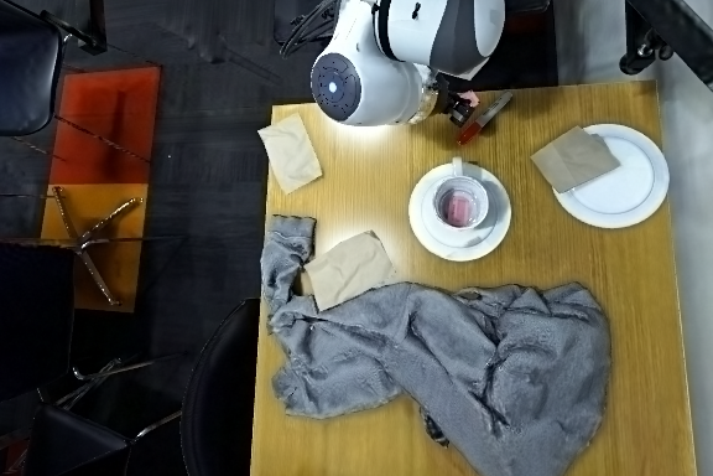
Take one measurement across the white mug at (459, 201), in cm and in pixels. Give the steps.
Physical size ≈ 8.9 cm
Opposite edges: (443, 180), (477, 225)
Apparent size = √((477 − 443)² + (225 − 180)²) = 56 px
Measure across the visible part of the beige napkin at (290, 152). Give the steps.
Physical size ≈ 10.1 cm
Opposite edges: (270, 162), (311, 144)
Apparent size = √((311 − 270)² + (162 − 144)²) = 45 px
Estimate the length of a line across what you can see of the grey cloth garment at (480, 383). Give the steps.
Physical size ≈ 59.1 cm
Opposite edges: (267, 331), (603, 413)
Apparent size = √((603 − 267)² + (413 − 331)²) = 346 px
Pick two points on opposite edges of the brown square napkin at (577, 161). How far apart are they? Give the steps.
Physical size ≈ 9.4 cm
Opposite edges: (560, 135), (589, 180)
Apparent size = √((589 − 560)² + (180 − 135)²) = 54 px
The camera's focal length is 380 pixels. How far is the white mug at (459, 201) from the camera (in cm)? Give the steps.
Distance from the camera = focal length × physical size / apparent size = 380 × 8.9 / 56 = 60.4 cm
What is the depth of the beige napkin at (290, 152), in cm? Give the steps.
Distance from the camera = focal length × physical size / apparent size = 380 × 10.1 / 45 = 85.3 cm
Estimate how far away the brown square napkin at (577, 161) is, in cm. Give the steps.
Distance from the camera = focal length × physical size / apparent size = 380 × 9.4 / 54 = 66.1 cm
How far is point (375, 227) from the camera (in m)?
0.756
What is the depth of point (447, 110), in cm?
58.5
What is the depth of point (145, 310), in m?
1.735
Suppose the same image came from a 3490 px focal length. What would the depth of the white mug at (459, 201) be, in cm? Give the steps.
Distance from the camera = focal length × physical size / apparent size = 3490 × 8.9 / 56 = 554.7 cm
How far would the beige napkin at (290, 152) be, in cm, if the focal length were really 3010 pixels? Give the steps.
Distance from the camera = focal length × physical size / apparent size = 3010 × 10.1 / 45 = 675.6 cm
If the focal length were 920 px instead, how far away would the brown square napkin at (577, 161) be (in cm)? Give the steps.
Distance from the camera = focal length × physical size / apparent size = 920 × 9.4 / 54 = 160.1 cm
